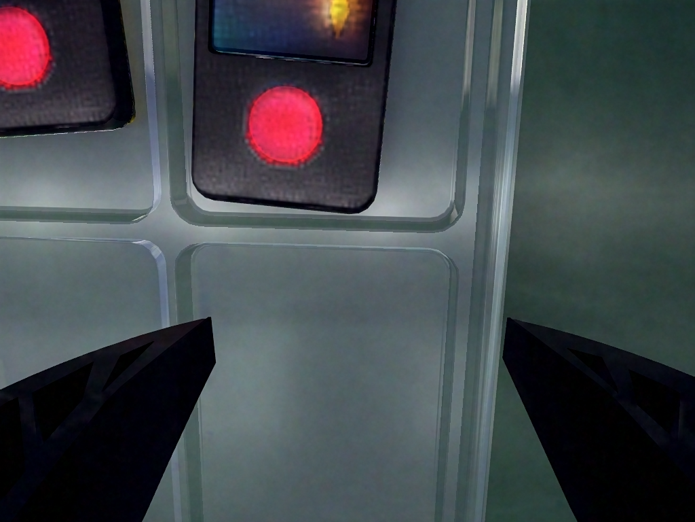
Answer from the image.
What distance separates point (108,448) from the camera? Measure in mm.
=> Roughly 78 millimeters
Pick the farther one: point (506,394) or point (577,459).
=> Point (506,394)
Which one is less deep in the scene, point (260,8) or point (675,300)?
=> Point (260,8)
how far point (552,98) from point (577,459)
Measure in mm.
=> Roughly 111 millimeters
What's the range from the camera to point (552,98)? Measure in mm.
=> Roughly 161 millimeters
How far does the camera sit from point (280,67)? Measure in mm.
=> Roughly 149 millimeters
